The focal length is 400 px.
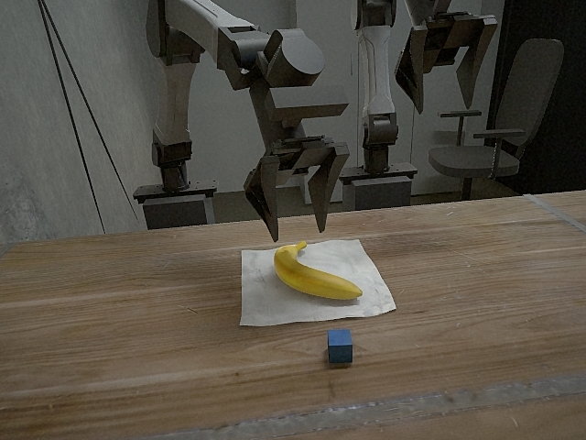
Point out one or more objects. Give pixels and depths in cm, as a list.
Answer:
- yellow toy banana [309,278]: 53.7 cm
- blue block [340,347]: 42.8 cm

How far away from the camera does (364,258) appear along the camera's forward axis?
24.91 inches

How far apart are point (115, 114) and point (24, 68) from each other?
2.309ft

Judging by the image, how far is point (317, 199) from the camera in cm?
54.4

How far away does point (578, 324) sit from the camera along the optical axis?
47.2 centimetres

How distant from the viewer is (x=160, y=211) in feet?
3.027

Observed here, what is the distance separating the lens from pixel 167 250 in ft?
2.299

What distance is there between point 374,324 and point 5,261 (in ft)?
2.111

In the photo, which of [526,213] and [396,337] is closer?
[396,337]

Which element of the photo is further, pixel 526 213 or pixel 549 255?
pixel 526 213

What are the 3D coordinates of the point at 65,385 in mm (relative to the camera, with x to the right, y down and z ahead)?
(-248, 180, 431)

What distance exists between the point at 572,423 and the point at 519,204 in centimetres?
52.5

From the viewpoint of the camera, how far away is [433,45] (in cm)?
61.1

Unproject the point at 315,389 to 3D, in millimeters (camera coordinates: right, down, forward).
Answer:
(23, 174, 408)

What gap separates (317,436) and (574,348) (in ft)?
0.998

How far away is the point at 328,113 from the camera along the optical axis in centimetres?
45.9

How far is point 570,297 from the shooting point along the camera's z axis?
518 millimetres

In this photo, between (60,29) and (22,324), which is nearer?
(22,324)
